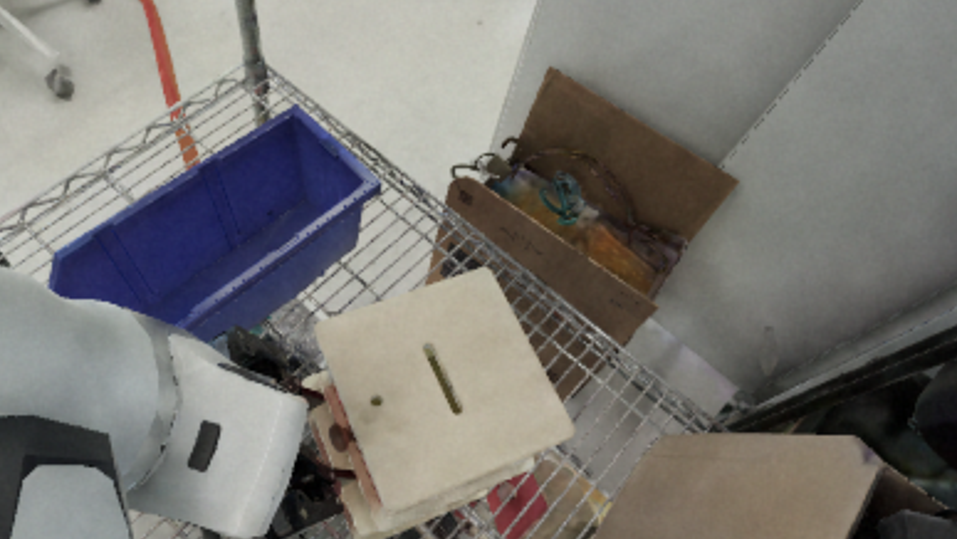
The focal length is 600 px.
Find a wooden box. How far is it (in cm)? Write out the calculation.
Position in the image: (468, 419)
Endpoints: (329, 436), (533, 349)
Size in pixels = √((533 − 329)² + (436 − 349)²) = 222 px
True size ≈ 17.0 cm
Distance = focal length × true size / size in pixels = 600 × 17.0 / 222 = 45.9 cm
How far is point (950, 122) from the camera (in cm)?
86.7
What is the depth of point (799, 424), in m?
1.047
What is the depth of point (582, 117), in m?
1.258
